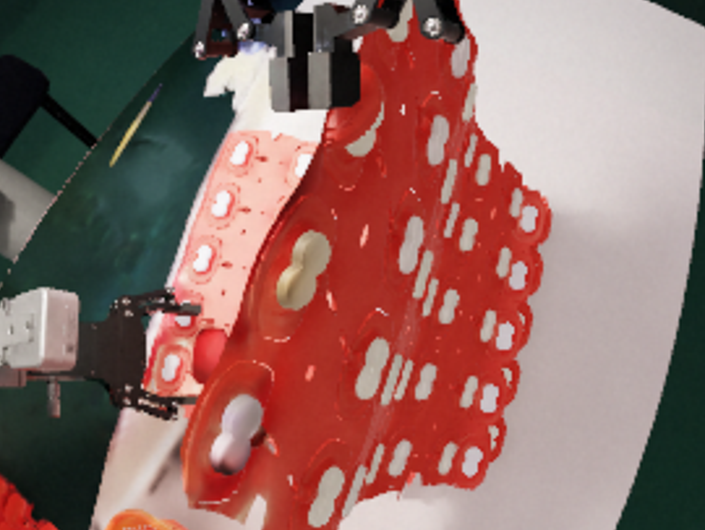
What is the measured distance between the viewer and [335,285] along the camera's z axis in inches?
7.39

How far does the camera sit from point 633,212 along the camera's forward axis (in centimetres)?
52.8

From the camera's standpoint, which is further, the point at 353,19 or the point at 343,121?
the point at 343,121

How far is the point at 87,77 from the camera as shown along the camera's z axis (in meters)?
1.71

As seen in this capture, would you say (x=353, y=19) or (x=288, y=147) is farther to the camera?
(x=288, y=147)

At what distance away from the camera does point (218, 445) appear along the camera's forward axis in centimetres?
14.3

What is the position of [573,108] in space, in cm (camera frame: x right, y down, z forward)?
(26.7, -20.1, 57.1)

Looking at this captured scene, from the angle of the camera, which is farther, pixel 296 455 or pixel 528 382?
pixel 528 382

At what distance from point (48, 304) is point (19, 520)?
1.641ft

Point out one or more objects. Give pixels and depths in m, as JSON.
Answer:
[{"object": "white sheet", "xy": [494, 1], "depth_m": 0.629}, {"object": "red sheet", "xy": [1, 507], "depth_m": 0.516}, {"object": "white crumpled tissue", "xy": [223, 79], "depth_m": 0.629}]

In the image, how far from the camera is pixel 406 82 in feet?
0.71

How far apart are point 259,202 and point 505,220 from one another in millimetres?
233

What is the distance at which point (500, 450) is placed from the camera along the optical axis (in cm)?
46.5

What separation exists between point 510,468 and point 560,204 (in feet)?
0.96

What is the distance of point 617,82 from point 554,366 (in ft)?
1.26

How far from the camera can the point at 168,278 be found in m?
0.56

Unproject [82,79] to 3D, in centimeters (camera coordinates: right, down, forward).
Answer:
(-103.3, -75.4, 171.2)

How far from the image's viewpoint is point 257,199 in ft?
1.62
